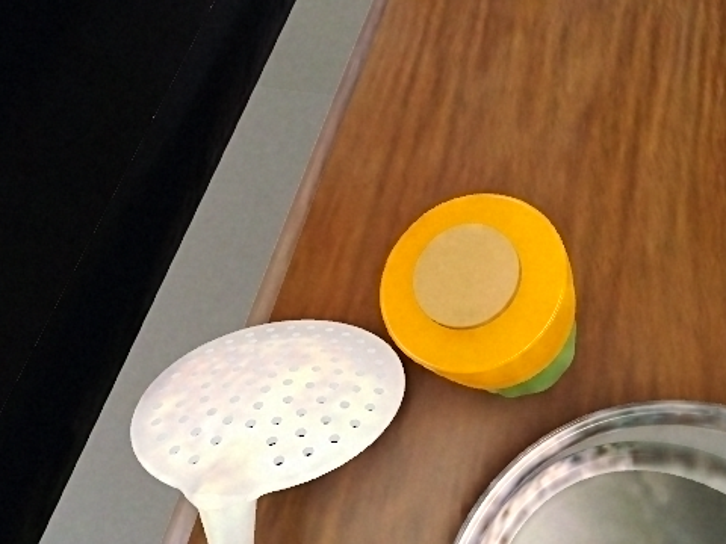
is the spot at <224, 487> behind the spot at <508, 516> depth-wise
(yes/no) Answer: No.
is the white ladle at <235, 372> behind the spot at <440, 157> depth-wise
(yes/no) Answer: No.
is the spot at <360, 502> behind the spot at <459, 263> depth-wise
(yes/no) Answer: Yes.
is the spot at <643, 506> behind the spot at <661, 165> depth-wise
(yes/no) Answer: No.
What is the Euclidean distance between the spot at <440, 157> and the white ladle at <235, 372>? Answer: ~9 cm.
how far between the spot at <661, 165> and the spot at <224, 487> Answer: ~14 cm.
How much distance lies between the spot at <508, 516> and the spot at <643, 506>, point to point? Answer: ~3 cm.
Estimate the true distance between the spot at <459, 263> and the spot at <360, 502>. Answer: ~7 cm.
